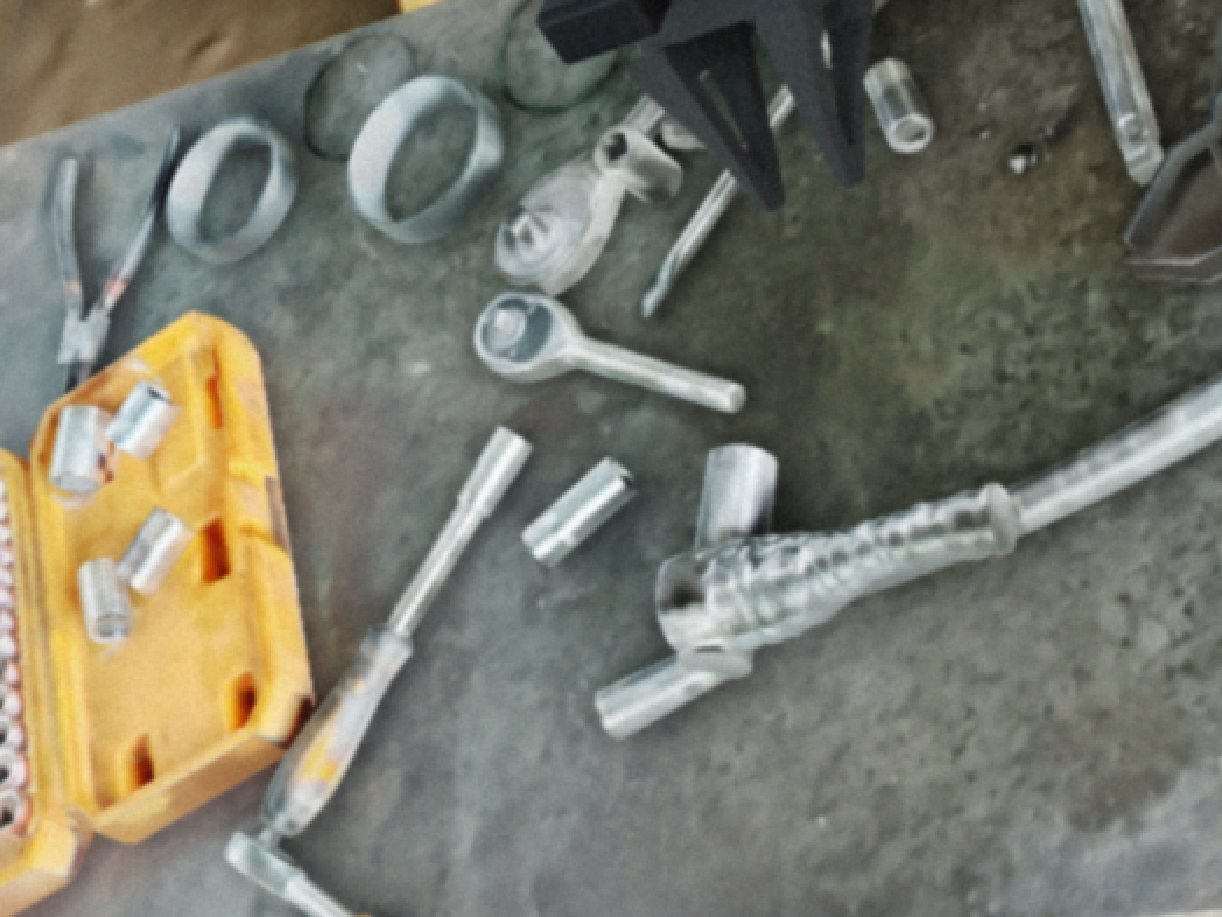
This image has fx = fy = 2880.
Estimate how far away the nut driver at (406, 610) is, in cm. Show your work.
Actual size ≈ 19.9 cm
Edge pixels: (275, 830), (513, 434)
Size in the image = √((513 - 275)² + (830 - 434)²) = 462 px
Distance from the camera = focal length · actual size / size in the image = 2880 · 19.9 / 462 = 124.1 cm
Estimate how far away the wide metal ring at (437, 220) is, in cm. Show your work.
Actual size ≈ 7.9 cm
Edge pixels: (375, 225), (476, 91)
Size in the image = √((476 - 375)² + (225 - 91)²) = 168 px
Distance from the camera = focal length · actual size / size in the image = 2880 · 7.9 / 168 = 135.4 cm
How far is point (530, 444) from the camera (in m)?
1.26
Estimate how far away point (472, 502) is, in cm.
125.4
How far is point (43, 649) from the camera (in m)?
1.37
